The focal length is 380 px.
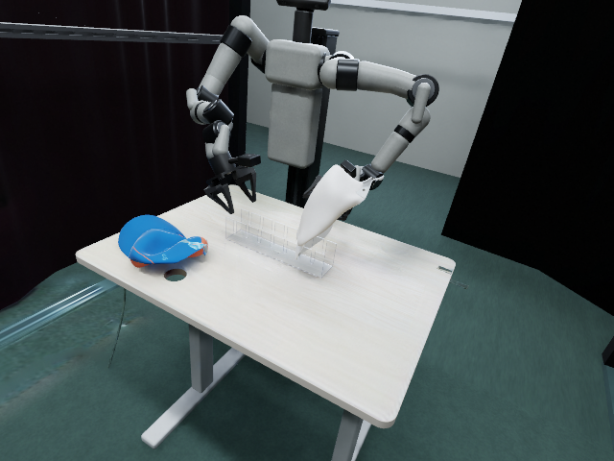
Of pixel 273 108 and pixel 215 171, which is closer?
pixel 215 171

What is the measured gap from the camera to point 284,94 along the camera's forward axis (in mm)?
1298

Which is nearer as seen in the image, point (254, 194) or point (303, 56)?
point (254, 194)

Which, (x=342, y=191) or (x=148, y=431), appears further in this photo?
(x=148, y=431)

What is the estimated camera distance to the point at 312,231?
798mm

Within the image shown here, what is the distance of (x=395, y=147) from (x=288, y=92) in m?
0.432

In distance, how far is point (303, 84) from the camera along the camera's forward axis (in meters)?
1.225

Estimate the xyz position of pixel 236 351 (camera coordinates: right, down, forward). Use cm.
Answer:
(-29.2, 50.2, 156.5)

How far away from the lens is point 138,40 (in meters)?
1.573

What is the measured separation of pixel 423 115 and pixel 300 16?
50.3 centimetres

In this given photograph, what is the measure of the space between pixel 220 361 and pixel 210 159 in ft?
2.975

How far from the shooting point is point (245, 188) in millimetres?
1031

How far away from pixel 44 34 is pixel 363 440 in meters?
1.754

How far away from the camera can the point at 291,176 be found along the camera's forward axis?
5.097 feet

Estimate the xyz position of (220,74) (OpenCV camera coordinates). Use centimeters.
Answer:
(-27.9, -50.1, 121.5)

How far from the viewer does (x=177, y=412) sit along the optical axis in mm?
1303

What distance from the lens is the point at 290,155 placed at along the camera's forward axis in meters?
1.381
